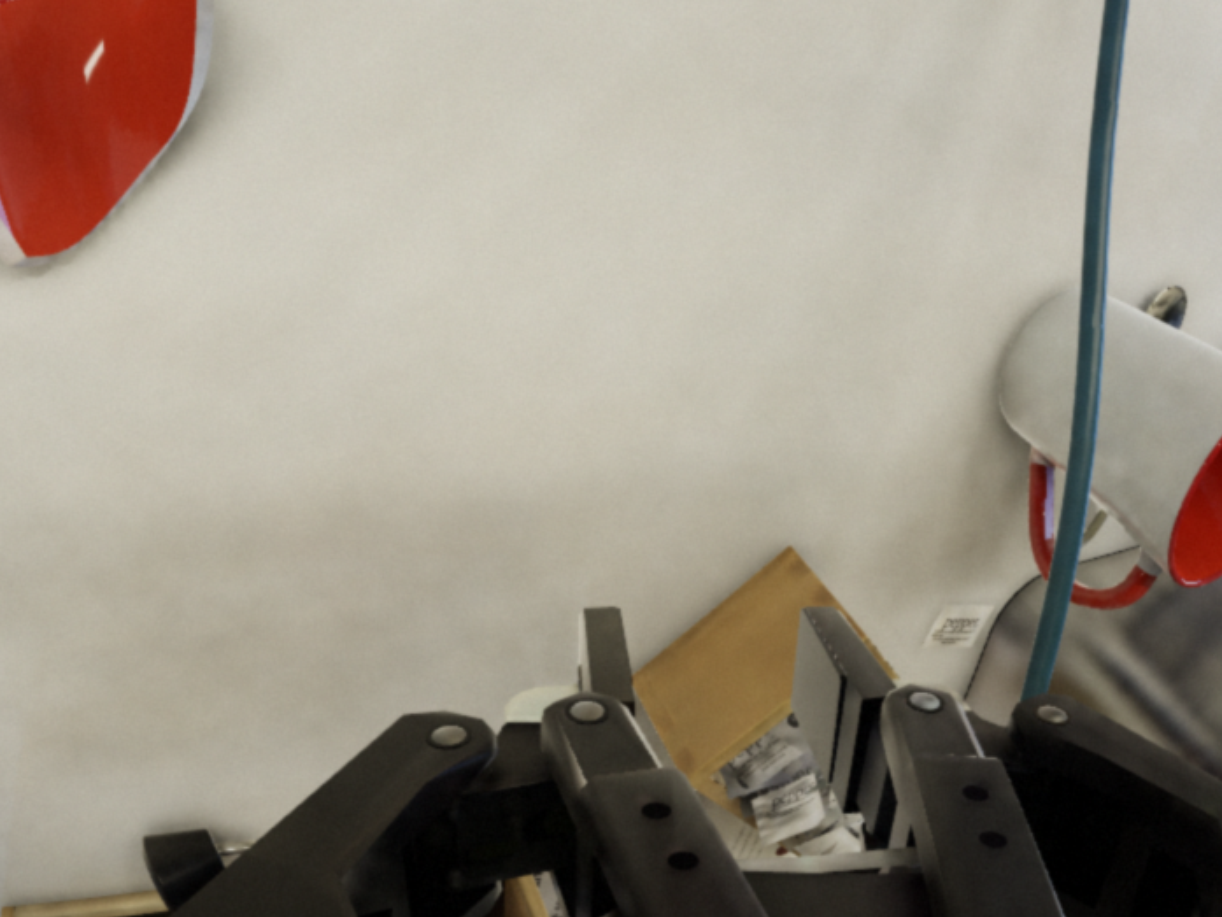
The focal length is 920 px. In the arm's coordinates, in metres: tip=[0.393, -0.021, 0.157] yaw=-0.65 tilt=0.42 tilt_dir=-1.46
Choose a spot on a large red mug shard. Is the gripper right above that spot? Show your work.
Large red mug shard: pixel (49, 99)
Going straight down, the gripper lands at: (500, 338)
Gap right in the image ~ -0.123 m
Gap up in the image ~ 0.092 m
Image right, in the arm's axes = (cos(yaw), sin(yaw)) = (cos(-0.65), sin(-0.65)) = (0.796, -0.605)
Image up, in the arm's axes = (-sin(yaw), cos(yaw)) = (0.605, 0.796)
Move = gap right * image right + gap up * image up = -0.123 * (0.796, -0.605) + 0.092 * (0.605, 0.796) = (-0.042, 0.148) m
New position = tip + move = (0.393, -0.021) + (-0.042, 0.148) = (0.351, 0.127) m
Length of the move = sqrt((-0.042)**2 + 0.148**2) = 0.154 m
Lined up (within 0.02 m)? 0.154 >= 0.02, so no
